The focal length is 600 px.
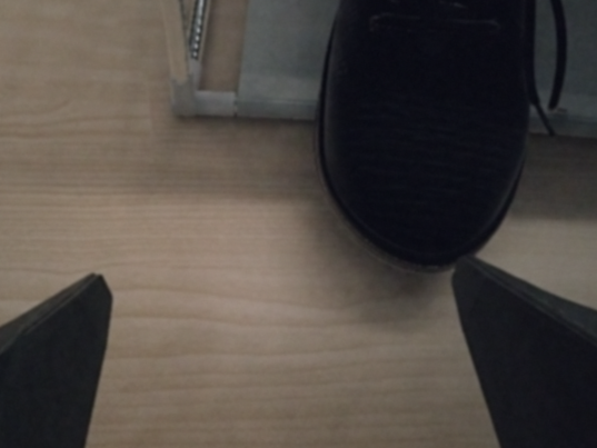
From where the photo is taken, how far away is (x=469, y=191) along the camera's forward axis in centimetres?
23.5

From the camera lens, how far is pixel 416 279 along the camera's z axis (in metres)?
0.295

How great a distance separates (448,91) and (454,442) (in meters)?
0.150

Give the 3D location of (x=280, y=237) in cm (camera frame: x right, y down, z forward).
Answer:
(-0.9, 0.7, 30.0)

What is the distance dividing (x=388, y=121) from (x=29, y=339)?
0.174m

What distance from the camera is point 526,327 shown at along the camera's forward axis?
113mm

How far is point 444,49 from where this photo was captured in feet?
0.823

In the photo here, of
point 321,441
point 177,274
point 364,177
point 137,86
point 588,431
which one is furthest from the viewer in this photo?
point 137,86

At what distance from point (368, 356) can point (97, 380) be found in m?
0.162

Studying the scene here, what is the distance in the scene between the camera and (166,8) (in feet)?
0.824

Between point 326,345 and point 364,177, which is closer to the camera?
point 364,177

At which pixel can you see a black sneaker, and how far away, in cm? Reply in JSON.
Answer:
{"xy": [396, 73], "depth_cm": 24.9}

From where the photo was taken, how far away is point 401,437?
267mm

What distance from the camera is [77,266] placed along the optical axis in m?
0.289

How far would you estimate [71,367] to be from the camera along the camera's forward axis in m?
0.125

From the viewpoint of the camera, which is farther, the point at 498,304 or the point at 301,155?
the point at 301,155

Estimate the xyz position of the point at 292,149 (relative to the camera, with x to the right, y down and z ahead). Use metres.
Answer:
(-0.003, -0.040, 0.320)

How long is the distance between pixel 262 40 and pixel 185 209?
4.32 inches
